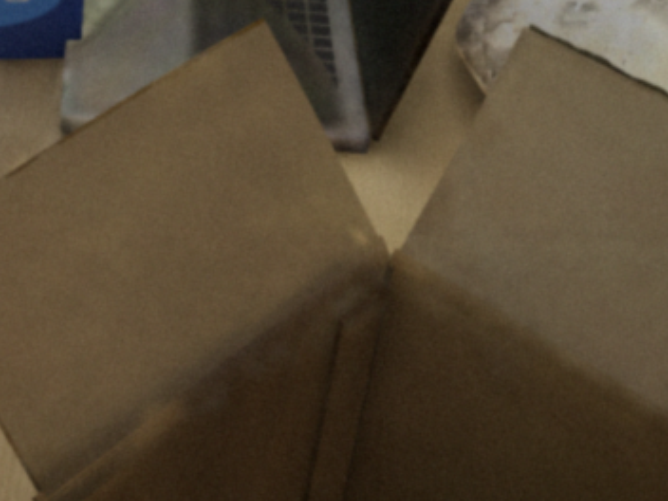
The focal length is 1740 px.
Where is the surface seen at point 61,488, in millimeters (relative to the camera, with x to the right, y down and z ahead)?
(-90, 78, 568)

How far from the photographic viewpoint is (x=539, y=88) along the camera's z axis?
0.684 metres

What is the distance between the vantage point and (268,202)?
66.3 centimetres

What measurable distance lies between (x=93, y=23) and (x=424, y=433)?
635mm

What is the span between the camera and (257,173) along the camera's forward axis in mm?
663

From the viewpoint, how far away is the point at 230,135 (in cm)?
65.8

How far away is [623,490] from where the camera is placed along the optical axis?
0.675m

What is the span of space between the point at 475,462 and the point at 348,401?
0.193ft

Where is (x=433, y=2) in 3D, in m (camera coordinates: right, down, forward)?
(0.066, -0.164, 1.167)

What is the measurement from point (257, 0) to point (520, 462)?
2.318ft

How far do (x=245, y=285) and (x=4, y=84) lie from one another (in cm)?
63.3

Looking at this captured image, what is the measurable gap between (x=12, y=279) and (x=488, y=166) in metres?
0.206

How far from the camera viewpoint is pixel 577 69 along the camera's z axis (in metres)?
0.678

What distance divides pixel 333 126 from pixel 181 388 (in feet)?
2.045

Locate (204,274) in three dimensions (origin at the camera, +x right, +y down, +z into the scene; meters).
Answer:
(-0.047, 0.009, 0.633)

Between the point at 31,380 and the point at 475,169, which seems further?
the point at 475,169

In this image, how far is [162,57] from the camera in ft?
4.121

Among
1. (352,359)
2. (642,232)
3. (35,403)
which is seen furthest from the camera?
(352,359)

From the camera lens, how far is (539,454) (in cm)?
69.5

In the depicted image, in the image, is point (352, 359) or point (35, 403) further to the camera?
point (352, 359)

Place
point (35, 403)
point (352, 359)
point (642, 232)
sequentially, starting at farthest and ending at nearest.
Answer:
point (352, 359) > point (642, 232) > point (35, 403)

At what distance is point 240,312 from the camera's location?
0.640 m
